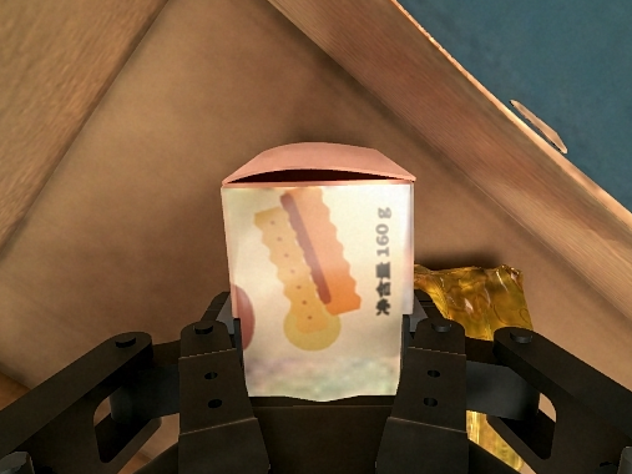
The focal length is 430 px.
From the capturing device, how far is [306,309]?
123 mm

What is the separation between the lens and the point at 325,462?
0.071 meters

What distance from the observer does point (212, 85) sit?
0.201 metres

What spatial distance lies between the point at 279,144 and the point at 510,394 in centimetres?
14.7

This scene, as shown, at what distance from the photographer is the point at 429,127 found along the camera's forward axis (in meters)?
0.174

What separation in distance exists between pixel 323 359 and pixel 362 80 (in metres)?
0.124

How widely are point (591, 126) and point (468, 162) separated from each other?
81mm

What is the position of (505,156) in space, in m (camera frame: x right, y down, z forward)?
(0.057, -0.024, 0.130)

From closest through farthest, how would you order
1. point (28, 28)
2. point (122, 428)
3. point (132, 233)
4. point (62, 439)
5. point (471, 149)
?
point (62, 439), point (122, 428), point (28, 28), point (471, 149), point (132, 233)

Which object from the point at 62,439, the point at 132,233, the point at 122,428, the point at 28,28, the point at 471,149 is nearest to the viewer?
the point at 62,439

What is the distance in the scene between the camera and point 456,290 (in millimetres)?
200

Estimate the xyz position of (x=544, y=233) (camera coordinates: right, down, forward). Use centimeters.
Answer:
(10.3, -0.1, 19.6)

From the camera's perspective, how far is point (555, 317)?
0.771 ft

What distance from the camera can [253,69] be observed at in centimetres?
19.9

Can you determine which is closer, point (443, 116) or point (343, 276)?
point (343, 276)

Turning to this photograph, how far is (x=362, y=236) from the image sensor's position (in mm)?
117

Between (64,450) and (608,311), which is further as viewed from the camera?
(608,311)

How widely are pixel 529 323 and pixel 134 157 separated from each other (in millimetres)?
199

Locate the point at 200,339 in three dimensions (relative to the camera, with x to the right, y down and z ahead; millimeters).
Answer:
(-29, 26, 109)

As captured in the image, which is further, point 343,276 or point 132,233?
point 132,233

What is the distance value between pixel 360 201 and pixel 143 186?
14.0 cm

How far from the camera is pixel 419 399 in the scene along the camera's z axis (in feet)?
0.250

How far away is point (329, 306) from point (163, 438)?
0.190m
